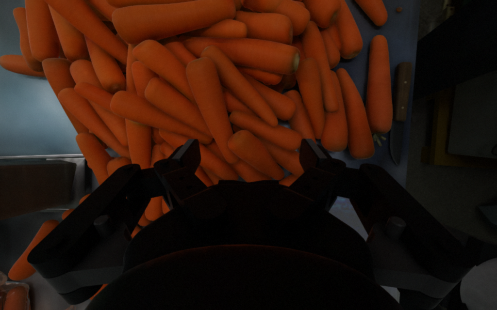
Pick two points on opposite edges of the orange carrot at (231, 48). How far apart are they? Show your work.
Real span ≈ 19.3 cm
Edge pixels: (184, 40), (298, 61)
Span in the image = √((298 - 184)² + (61 - 40)²) = 116 px
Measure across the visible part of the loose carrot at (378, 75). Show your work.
Real span ≈ 21.8 cm
Edge pixels: (378, 34), (378, 146)
Span in the image = 146 - 34 = 112 px
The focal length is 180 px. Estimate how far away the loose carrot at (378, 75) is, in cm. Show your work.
Depth = focal length × real span / span in the image = 180 × 21.8 / 112 = 35.0 cm
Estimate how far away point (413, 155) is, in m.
1.12
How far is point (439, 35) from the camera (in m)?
0.54
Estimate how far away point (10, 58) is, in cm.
41.8
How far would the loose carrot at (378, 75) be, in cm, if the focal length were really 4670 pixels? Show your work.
Depth = focal length × real span / span in the image = 4670 × 21.8 / 112 = 909.0 cm
